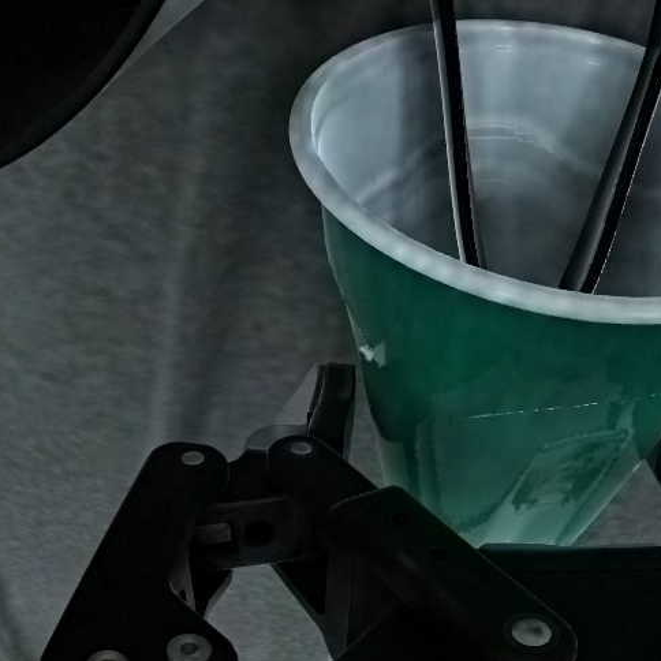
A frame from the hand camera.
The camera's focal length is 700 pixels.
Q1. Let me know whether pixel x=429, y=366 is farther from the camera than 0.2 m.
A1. no

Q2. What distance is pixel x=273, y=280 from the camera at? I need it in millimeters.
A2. 199 mm

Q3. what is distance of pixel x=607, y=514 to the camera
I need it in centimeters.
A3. 25.3 cm

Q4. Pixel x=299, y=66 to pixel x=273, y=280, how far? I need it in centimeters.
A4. 6.4 cm

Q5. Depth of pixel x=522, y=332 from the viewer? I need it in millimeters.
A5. 94 mm

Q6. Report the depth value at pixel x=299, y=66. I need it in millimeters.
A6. 160 mm

